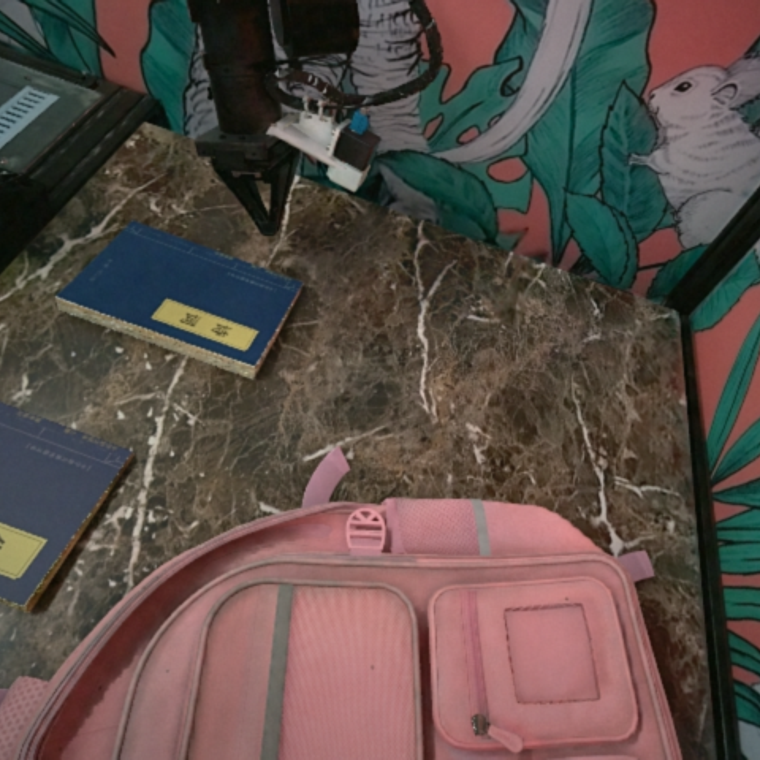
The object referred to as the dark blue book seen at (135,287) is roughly 0.19 m long.
